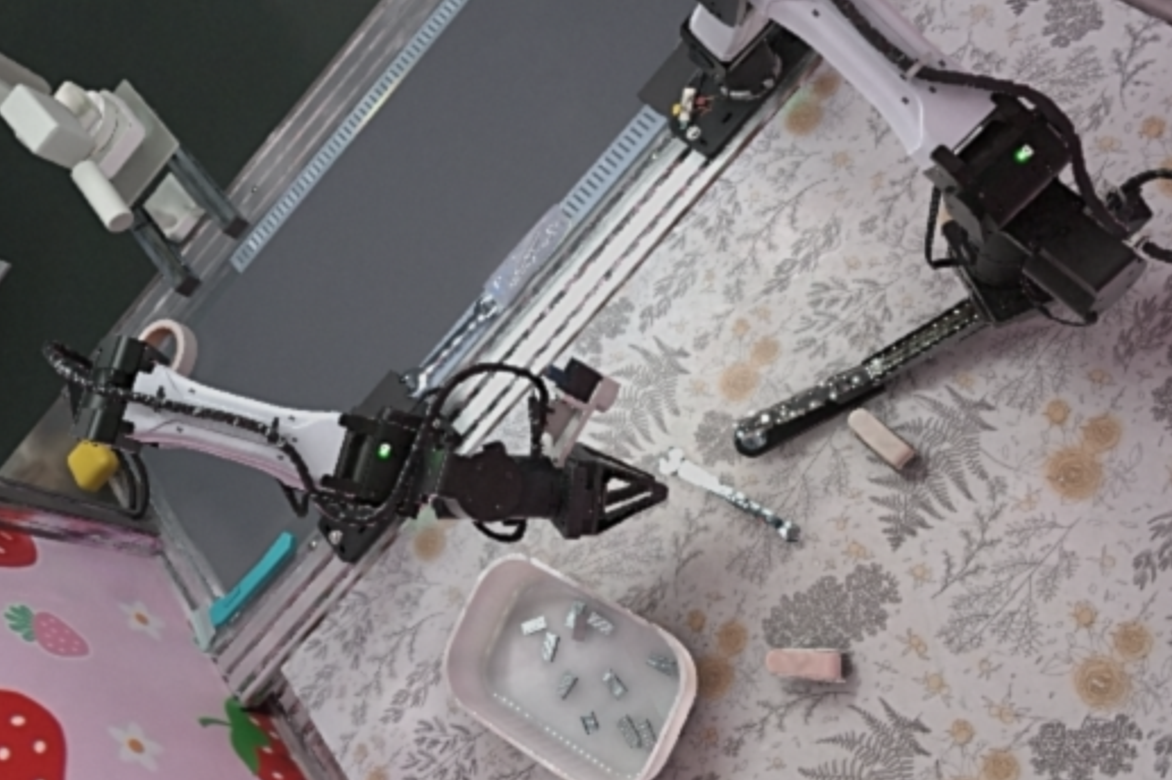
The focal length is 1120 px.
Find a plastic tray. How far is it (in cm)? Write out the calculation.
Location: (497, 651)
Edges: (525, 753), (609, 601)
Span in pixels = √((609 − 525)² + (753 − 601)²) = 174 px
Real span ≈ 17.0 cm
Distance from the camera = focal length × real span ÷ span in pixels = 1120 × 17.0 ÷ 174 = 109.4 cm
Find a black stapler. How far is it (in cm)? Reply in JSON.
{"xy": [862, 388], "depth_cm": 104.8}
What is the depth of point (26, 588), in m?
1.20
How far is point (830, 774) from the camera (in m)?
0.98
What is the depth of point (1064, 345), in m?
0.99
